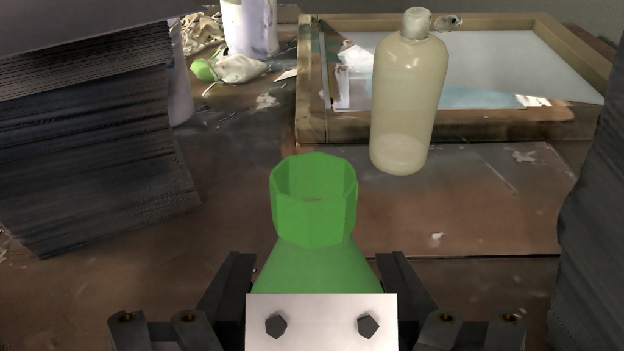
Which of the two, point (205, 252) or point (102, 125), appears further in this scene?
point (205, 252)

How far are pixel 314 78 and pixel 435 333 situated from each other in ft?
2.173

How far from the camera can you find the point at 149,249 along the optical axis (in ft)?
1.644

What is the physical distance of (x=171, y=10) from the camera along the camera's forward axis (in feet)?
1.195

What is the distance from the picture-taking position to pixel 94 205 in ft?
1.629

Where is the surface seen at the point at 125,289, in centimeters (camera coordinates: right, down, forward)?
(-18.6, 11.4, 45.8)

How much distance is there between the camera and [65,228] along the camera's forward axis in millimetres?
492

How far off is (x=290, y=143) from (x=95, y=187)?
0.277 m

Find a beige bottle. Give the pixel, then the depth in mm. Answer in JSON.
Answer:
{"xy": [394, 77], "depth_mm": 507}

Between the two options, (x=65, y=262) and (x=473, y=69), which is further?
(x=473, y=69)

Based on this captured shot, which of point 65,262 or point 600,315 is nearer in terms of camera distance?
point 600,315

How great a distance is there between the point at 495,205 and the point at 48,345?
0.492 meters

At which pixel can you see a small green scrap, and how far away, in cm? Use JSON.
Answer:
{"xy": [205, 72], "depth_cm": 81.2}

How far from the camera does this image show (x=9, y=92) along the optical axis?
37.3cm

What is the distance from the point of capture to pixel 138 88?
1.471 ft

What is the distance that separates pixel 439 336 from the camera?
136 mm

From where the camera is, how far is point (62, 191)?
479 mm

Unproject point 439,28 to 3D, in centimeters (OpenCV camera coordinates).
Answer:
(13.9, -16.0, 49.8)

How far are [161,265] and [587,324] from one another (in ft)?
1.284
